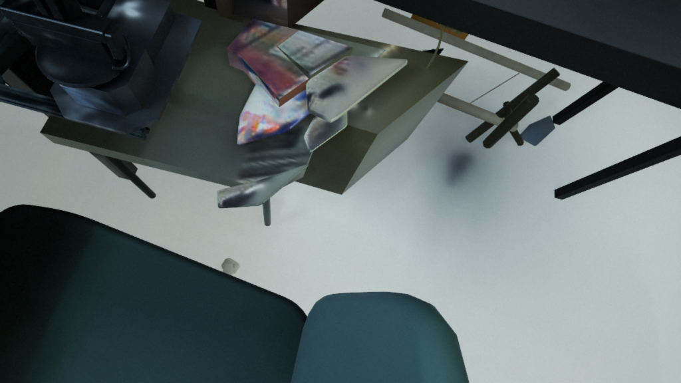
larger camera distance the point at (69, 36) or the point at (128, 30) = The point at (128, 30)
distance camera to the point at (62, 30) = 393 millimeters
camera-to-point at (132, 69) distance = 458 millimeters
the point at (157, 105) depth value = 511 millimeters
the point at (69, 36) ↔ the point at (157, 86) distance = 131 millimeters
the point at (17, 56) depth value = 547 millimeters
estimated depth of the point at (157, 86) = 520 millimeters
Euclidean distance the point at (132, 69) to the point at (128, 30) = 95 millimeters
